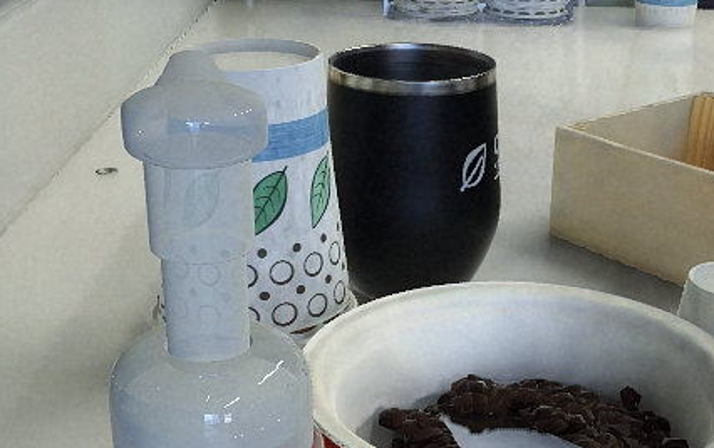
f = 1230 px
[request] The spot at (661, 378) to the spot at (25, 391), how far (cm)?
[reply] Around 26.5 cm, point to point.
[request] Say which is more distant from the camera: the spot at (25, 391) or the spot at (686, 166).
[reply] The spot at (686, 166).
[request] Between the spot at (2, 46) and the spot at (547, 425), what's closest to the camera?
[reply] The spot at (547, 425), by the look of it.
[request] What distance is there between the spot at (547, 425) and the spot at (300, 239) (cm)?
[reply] About 13.3 cm.
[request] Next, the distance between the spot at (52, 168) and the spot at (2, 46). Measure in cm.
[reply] roughly 11.1 cm
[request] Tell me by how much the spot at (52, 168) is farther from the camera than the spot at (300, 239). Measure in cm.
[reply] Roughly 30.3 cm.
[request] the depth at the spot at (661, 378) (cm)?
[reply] Approximately 44.7 cm.
